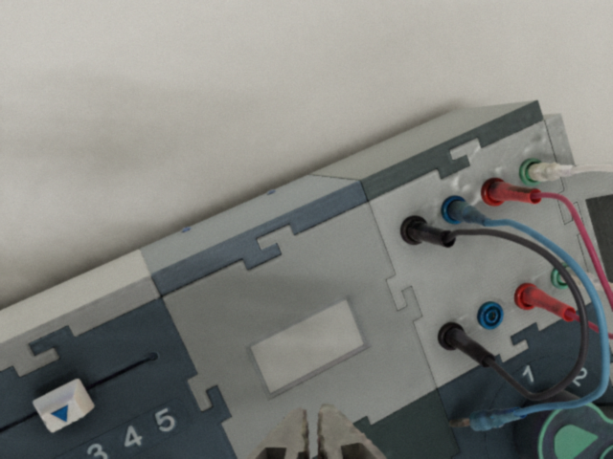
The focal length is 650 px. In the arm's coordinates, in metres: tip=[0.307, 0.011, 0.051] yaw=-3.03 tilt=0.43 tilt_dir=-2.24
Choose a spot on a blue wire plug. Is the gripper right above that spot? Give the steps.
Blue wire plug: pixel (465, 213)
Spot straight below the gripper: (218, 303)
Gap right in the image ≈ 0.110 m
Gap up in the image ≈ 0.036 m
Image right, in the arm's axes = (cos(yaw), sin(yaw)) = (cos(-3.03), sin(-3.03)) = (-0.994, -0.111)
Image up, in the arm's axes = (-sin(yaw), cos(yaw)) = (0.111, -0.994)
Move = gap right × image right + gap up × image up = 0.110 × (-0.994, -0.111) + 0.036 × (0.111, -0.994) = (-0.105, -0.048) m
Goal = tip + move = (0.307, 0.011) + (-0.105, -0.048) = (0.202, -0.037) m
Distance to move = √((-0.105)² + (-0.048)²) = 0.115 m
Lined up (within 0.02 m)? 0.115 ≥ 0.02, so no
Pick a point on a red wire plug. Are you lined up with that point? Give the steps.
Red wire plug: pixel (542, 298)
Spot straight below the gripper: (218, 303)
Gap right in the image ≈ 0.152 m
Gap up in the image ≈ -0.006 m
Image right, in the arm's axes = (cos(yaw), sin(yaw)) = (cos(-3.03), sin(-3.03)) = (-0.994, -0.111)
Image up, in the arm's axes = (-sin(yaw), cos(yaw)) = (0.111, -0.994)
Move = gap right × image right + gap up × image up = 0.152 × (-0.994, -0.111) + (-0.006) × (0.111, -0.994) = (-0.152, -0.011) m
Goal = tip + move = (0.307, 0.011) + (-0.152, -0.011) = (0.155, 0.000) m
Distance to move = √((-0.152)² + (-0.011)²) = 0.152 m
Lined up (within 0.02 m)? 0.152 ≥ 0.02, so no
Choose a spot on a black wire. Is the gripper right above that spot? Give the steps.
Black wire: pixel (557, 267)
Spot straight below the gripper: (218, 303)
Gap right in the image ≈ 0.104 m
Gap up in the image ≈ 0.025 m
Image right, in the arm's axes = (cos(yaw), sin(yaw)) = (cos(-3.03), sin(-3.03)) = (-0.994, -0.111)
Image up, in the arm's axes = (-sin(yaw), cos(yaw)) = (0.111, -0.994)
Move = gap right × image right + gap up × image up = 0.104 × (-0.994, -0.111) + 0.025 × (0.111, -0.994) = (-0.101, -0.036) m
Goal = tip + move = (0.307, 0.011) + (-0.101, -0.036) = (0.206, -0.025) m
Distance to move = √((-0.101)² + (-0.036)²) = 0.107 m
Lined up (within 0.02 m)? 0.107 ≥ 0.02, so no
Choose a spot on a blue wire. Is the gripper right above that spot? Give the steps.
Blue wire: pixel (511, 224)
Spot straight below the gripper: (218, 303)
Gap right in the image ≈ 0.111 m
Gap up in the image ≈ 0.035 m
Image right, in the arm's axes = (cos(yaw), sin(yaw)) = (cos(-3.03), sin(-3.03)) = (-0.994, -0.111)
Image up, in the arm's axes = (-sin(yaw), cos(yaw)) = (0.111, -0.994)
Move = gap right × image right + gap up × image up = 0.111 × (-0.994, -0.111) + 0.035 × (0.111, -0.994) = (-0.106, -0.047) m
Goal = tip + move = (0.307, 0.011) + (-0.106, -0.047) = (0.201, -0.036) m
Distance to move = √((-0.106)² + (-0.047)²) = 0.116 m
Lined up (within 0.02 m)? 0.116 ≥ 0.02, so no
